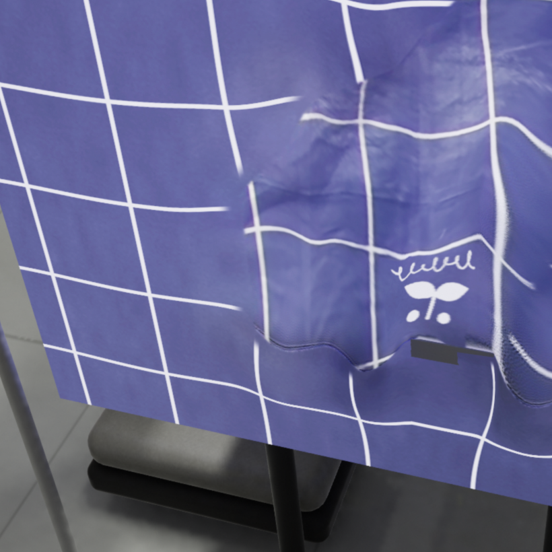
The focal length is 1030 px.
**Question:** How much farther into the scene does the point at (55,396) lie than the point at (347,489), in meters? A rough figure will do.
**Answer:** 0.4 m

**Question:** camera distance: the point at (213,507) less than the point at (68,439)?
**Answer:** Yes

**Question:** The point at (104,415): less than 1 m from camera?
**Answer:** No

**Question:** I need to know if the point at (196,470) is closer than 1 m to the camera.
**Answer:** No

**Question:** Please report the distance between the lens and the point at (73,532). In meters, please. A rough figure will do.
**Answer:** 2.0 m

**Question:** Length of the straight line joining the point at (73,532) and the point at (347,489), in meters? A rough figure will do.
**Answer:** 0.5 m

